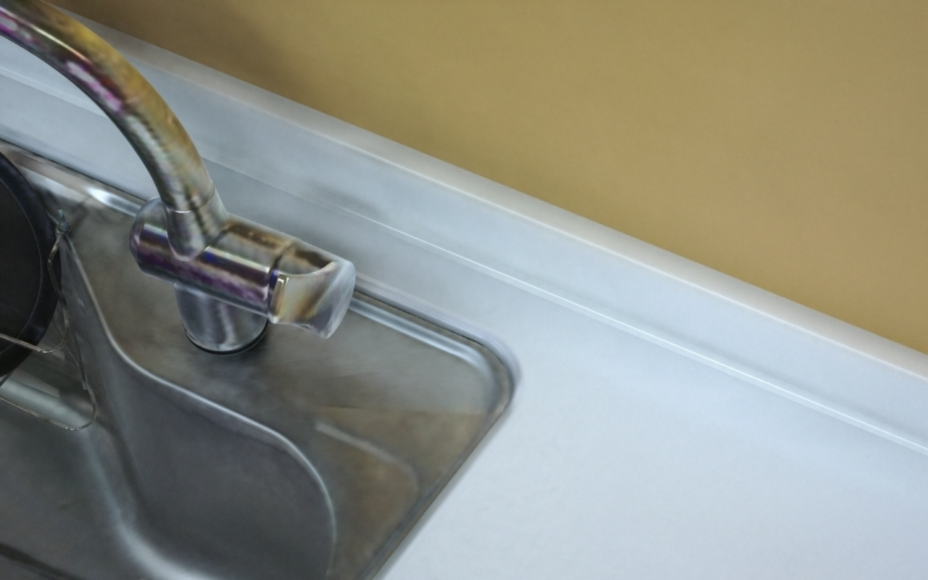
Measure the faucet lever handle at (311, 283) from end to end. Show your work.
True span ≈ 4.7 cm
Endpoints: (297, 327), (323, 250)
Apparent span = √((323 − 297)² + (327 − 250)²) = 81 px
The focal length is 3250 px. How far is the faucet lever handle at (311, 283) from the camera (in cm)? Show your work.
Distance from the camera = focal length × true span ÷ apparent span = 3250 × 4.7 ÷ 81 = 188.6 cm
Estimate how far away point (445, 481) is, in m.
1.837
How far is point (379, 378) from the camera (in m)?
1.904
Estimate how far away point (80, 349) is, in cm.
211.7
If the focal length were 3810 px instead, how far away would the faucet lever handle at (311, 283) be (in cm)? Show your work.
Distance from the camera = focal length × true span ÷ apparent span = 3810 × 4.7 ÷ 81 = 221.1 cm
